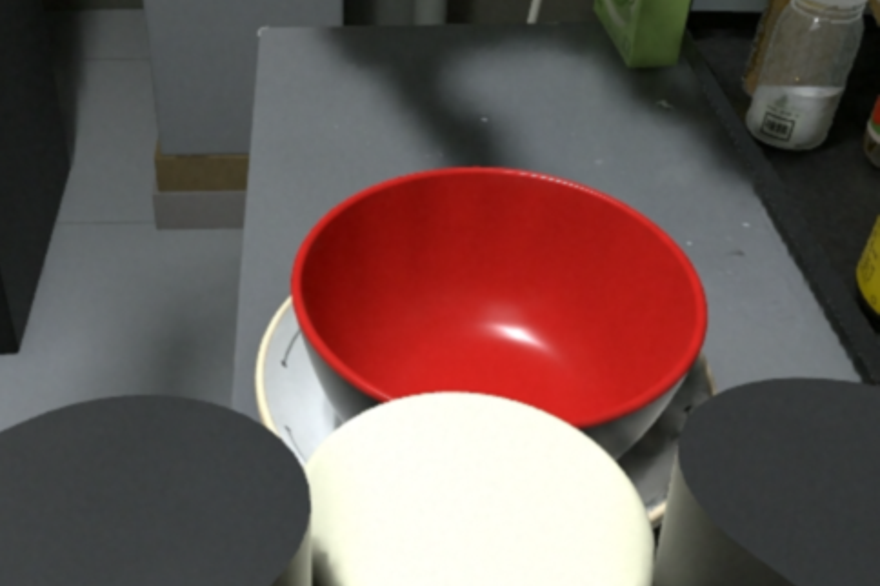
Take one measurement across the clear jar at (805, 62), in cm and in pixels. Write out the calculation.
Real size ≈ 4.5 cm
Edges: (767, 49), (847, 77)
Size in the image = √((847 − 767)² + (77 − 49)²) = 85 px
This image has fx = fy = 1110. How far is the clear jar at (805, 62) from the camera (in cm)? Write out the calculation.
Distance from the camera = focal length × real size / size in the image = 1110 × 4.5 / 85 = 58.8 cm
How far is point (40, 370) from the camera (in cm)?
169.2
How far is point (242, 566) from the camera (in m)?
0.069
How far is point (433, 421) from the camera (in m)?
0.095
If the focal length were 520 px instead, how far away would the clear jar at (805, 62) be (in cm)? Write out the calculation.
Distance from the camera = focal length × real size / size in the image = 520 × 4.5 / 85 = 27.5 cm
